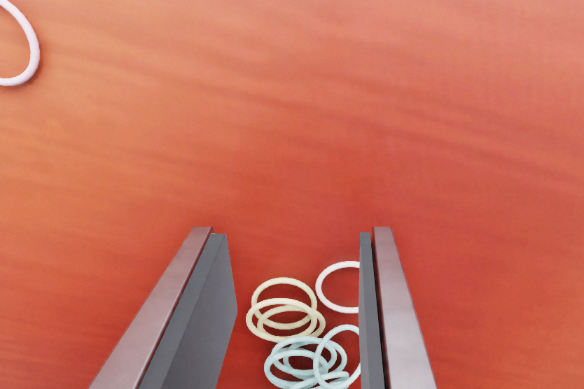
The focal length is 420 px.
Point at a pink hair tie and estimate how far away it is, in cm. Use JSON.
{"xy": [36, 57], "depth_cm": 9.4}
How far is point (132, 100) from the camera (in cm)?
10.1
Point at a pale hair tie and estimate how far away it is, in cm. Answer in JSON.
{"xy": [346, 310], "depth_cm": 12.9}
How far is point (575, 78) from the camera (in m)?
0.10
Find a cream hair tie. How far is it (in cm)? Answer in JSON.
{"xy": [255, 308], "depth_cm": 12.1}
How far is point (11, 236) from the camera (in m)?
0.12
